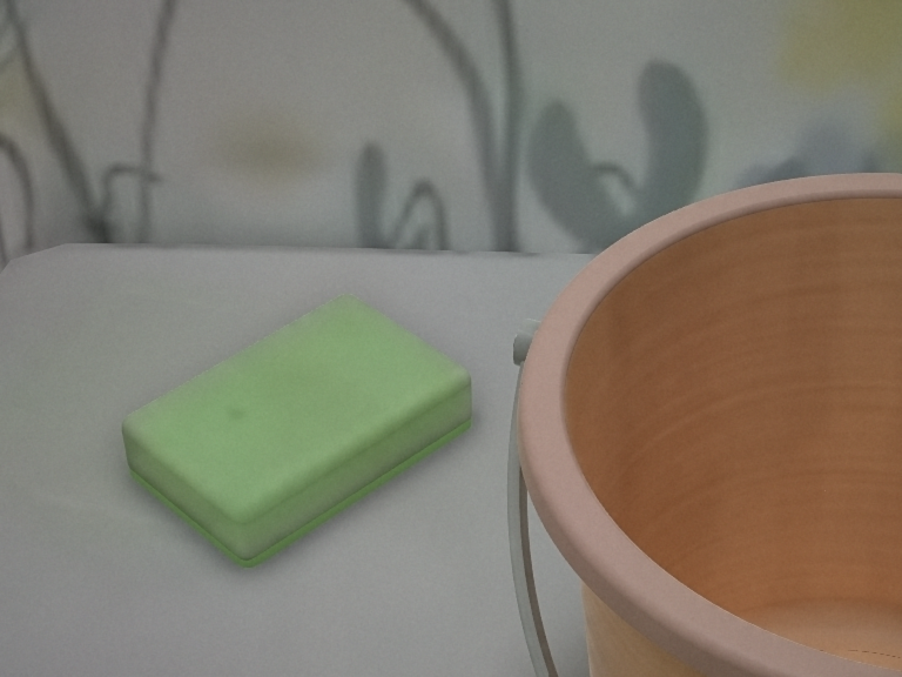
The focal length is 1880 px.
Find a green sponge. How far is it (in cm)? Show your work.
Position in the image: (293, 435)
Edges: (167, 506), (423, 341)
Size in the image = √((423 − 167)² + (506 − 341)²) = 305 px
Physical size ≈ 10.9 cm
Distance from the camera = focal length × physical size / size in the image = 1880 × 10.9 / 305 = 67.2 cm
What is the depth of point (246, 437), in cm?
64.0
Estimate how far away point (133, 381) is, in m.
0.706
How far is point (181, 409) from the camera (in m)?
0.653
